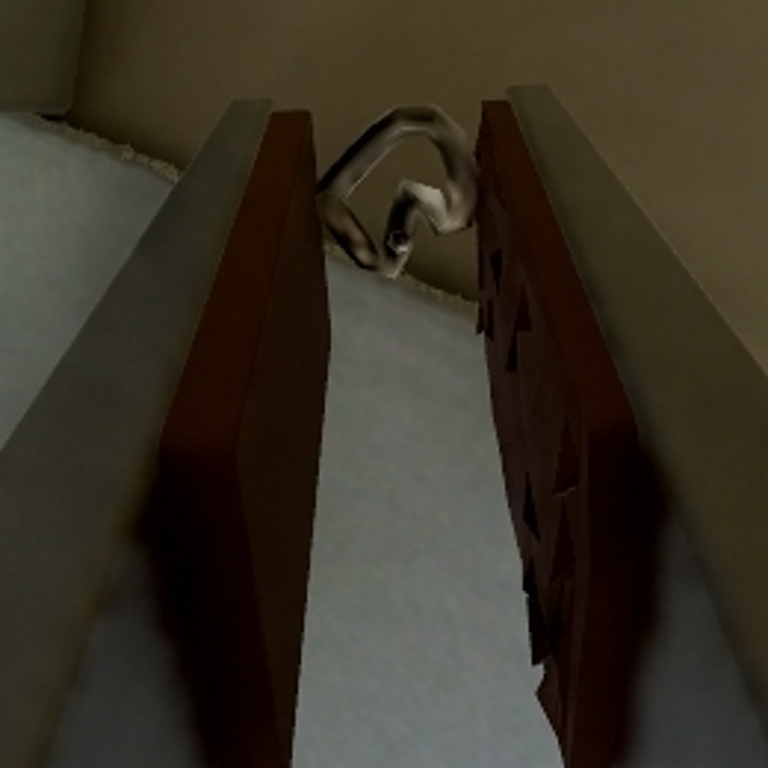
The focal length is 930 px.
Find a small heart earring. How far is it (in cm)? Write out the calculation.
Pixel: (459, 190)
Edge pixels: (331, 234), (469, 142)
Span in the image = √((469 - 331)² + (234 - 142)²) = 166 px
Actual span ≈ 1.3 cm
Depth = focal length × actual span / span in the image = 930 × 1.3 / 166 = 7.3 cm
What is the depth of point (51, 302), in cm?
21.9
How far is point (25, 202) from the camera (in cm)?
21.8
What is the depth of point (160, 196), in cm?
19.8
